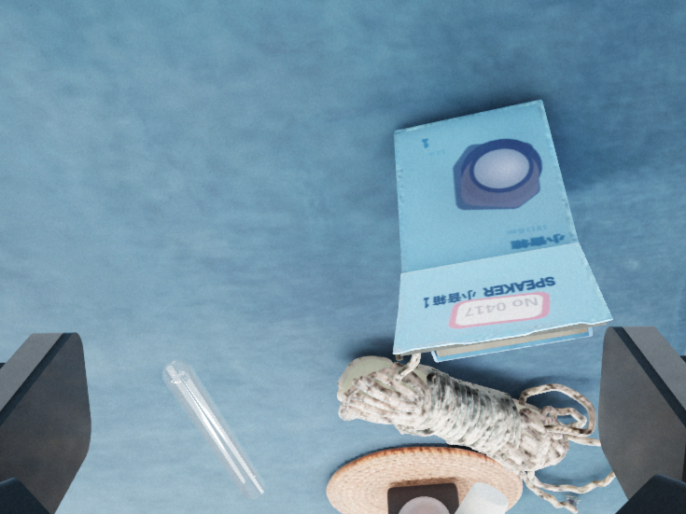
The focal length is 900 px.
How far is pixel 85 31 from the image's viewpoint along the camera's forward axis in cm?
37.1

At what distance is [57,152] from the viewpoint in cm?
42.9

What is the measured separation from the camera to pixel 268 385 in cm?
61.0

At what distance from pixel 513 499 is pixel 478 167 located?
1.417 feet

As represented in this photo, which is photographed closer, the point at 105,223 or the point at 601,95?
the point at 601,95

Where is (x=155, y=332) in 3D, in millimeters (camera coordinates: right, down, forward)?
(-116, 47, 557)

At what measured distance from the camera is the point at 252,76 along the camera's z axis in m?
0.39

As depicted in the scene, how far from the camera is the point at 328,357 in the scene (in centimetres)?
58.0

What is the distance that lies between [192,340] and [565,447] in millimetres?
263

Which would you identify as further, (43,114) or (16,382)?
(43,114)

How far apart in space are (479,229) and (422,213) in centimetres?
2.7

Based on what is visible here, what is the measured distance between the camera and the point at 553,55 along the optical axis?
38.1 centimetres

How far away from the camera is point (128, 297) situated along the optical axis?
526mm

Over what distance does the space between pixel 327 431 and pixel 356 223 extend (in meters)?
0.24

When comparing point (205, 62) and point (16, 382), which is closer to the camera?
point (16, 382)

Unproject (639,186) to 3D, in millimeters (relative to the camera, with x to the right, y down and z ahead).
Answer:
(146, -35, 447)

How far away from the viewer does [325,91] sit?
15.65 inches
